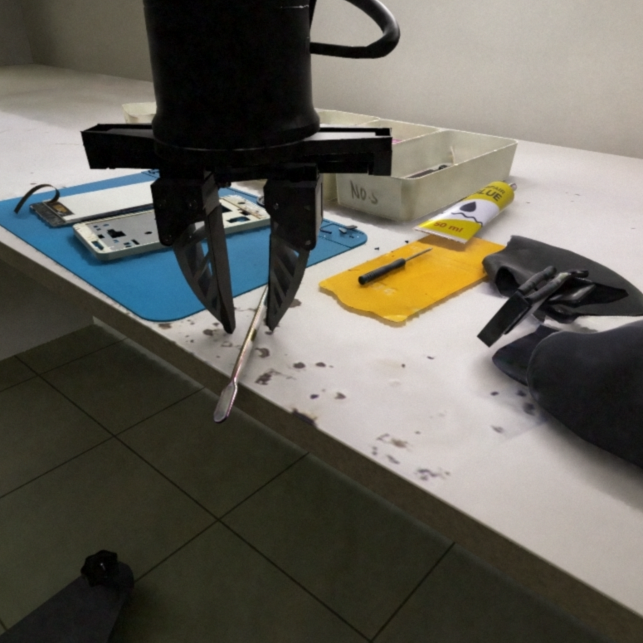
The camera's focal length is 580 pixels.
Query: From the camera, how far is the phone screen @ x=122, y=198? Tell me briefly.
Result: About 52.6cm from the camera.
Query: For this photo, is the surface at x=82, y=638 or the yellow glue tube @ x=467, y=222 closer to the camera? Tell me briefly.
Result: That would be the yellow glue tube @ x=467, y=222.
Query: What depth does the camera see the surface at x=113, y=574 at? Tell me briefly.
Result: It's roughly 101.6cm from the lens.
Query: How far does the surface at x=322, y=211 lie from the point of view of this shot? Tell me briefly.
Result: Close to 30.5cm.
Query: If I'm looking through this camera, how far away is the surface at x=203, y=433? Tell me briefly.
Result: I'd say 148.8cm.
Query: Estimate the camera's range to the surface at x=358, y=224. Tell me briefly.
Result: 49.0cm from the camera.
